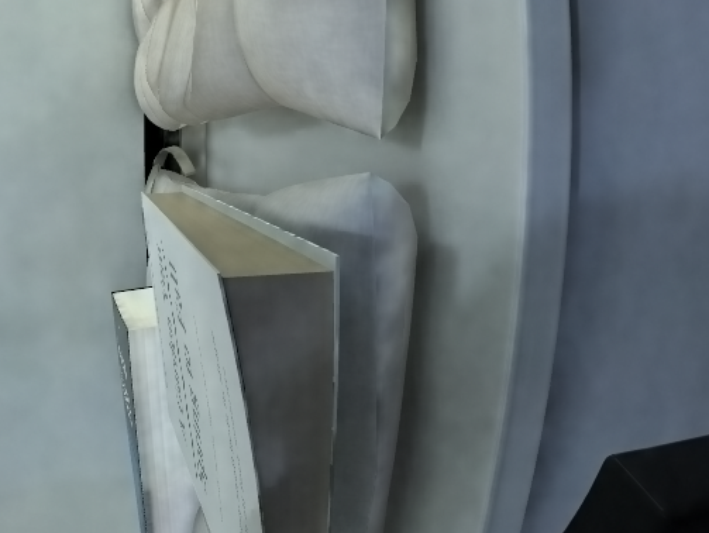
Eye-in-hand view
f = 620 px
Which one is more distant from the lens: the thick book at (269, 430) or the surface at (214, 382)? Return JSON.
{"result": "surface at (214, 382)"}
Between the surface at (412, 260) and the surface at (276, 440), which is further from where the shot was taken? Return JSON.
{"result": "surface at (412, 260)"}
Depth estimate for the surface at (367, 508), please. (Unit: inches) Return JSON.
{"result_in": 9.6}
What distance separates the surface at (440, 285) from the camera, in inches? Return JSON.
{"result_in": 9.2}
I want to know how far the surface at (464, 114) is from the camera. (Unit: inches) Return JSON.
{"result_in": 8.4}
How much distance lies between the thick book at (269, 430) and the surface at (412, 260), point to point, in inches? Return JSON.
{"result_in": 4.1}
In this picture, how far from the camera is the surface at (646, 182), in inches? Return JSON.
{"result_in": 8.9}
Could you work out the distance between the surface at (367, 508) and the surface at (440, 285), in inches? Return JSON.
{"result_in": 3.8}
